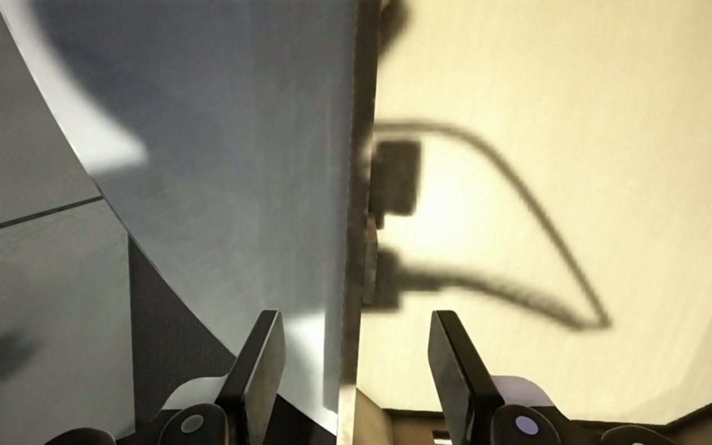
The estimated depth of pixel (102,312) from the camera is 92 cm.
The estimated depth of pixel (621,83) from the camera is 16 cm.
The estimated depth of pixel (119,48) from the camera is 16 cm.
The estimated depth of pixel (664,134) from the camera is 16 cm.
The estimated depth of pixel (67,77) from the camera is 17 cm.
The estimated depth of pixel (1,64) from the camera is 56 cm.
